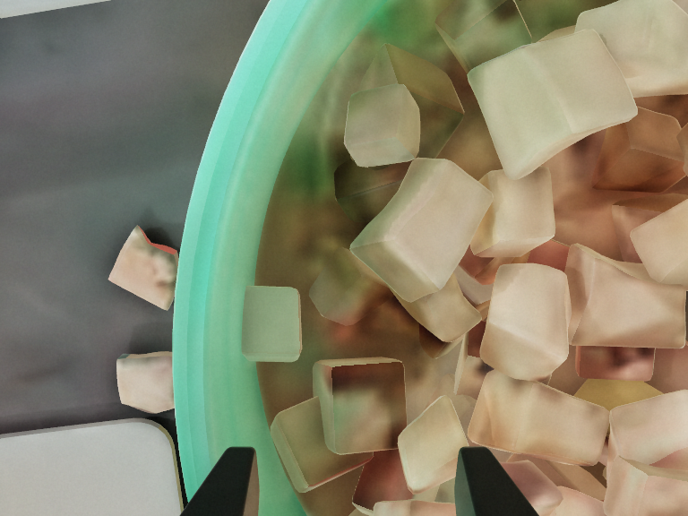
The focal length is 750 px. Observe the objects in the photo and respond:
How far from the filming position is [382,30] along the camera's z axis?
0.683 feet

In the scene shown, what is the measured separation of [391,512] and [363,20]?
12.8cm

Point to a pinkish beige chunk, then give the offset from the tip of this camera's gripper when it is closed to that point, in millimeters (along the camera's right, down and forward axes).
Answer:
(151, 279), offset (-70, -24, 155)

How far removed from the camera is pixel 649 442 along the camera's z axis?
0.189 meters

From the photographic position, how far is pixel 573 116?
16.0 cm

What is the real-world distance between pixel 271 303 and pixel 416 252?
0.051 metres

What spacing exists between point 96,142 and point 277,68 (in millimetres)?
158

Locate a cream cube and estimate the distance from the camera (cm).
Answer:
(538,115), 16.2 cm

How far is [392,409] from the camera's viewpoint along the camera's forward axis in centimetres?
20.1

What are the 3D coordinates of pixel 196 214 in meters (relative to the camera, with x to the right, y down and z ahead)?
(-0.026, -0.008, 0.132)

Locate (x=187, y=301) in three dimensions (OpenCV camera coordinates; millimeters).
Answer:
(-28, 8, 134)

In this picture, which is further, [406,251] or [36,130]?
[36,130]

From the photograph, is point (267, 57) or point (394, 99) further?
point (394, 99)

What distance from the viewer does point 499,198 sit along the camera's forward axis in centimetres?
17.9

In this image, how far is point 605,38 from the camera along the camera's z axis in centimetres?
17.4

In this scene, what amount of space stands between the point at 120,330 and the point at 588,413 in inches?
6.71

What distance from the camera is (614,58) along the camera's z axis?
173mm

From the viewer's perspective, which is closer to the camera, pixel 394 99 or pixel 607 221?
pixel 394 99

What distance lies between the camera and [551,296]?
0.184 metres
